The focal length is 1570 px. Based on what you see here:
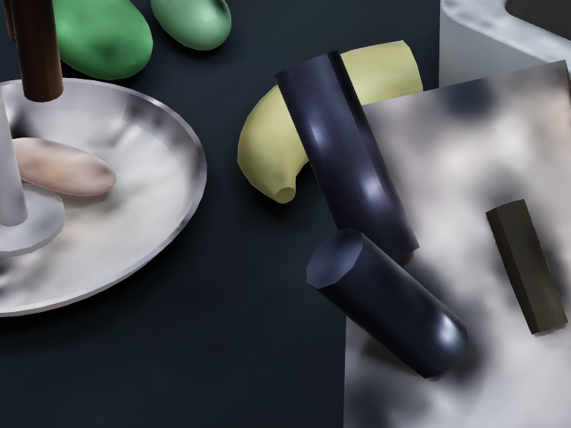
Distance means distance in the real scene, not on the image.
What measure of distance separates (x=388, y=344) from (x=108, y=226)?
213mm

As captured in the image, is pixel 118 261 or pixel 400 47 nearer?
pixel 118 261

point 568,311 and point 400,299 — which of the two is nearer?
point 400,299

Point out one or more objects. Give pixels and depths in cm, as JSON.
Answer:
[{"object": "knife handle", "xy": [421, 317], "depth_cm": 40.5}, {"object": "pale food", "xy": [43, 160], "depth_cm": 60.5}]

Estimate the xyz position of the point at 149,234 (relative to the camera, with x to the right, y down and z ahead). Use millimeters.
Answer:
(-51, 8, 591)

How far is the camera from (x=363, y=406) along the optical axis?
1.358 feet

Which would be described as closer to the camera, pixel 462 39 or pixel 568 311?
pixel 568 311

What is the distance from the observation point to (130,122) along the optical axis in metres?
0.639

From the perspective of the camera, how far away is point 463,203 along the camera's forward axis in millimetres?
434

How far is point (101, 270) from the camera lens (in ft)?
1.901

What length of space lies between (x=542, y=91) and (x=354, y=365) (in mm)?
97

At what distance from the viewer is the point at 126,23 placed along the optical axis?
659 mm

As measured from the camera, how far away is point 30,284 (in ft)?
1.890

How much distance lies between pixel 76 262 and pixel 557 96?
0.698 ft

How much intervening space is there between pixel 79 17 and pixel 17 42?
0.423 ft

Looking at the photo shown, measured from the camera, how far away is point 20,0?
0.520m

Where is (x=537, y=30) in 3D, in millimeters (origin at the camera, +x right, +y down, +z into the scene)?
(98, -71, 608)

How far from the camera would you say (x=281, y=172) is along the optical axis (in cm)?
59.0
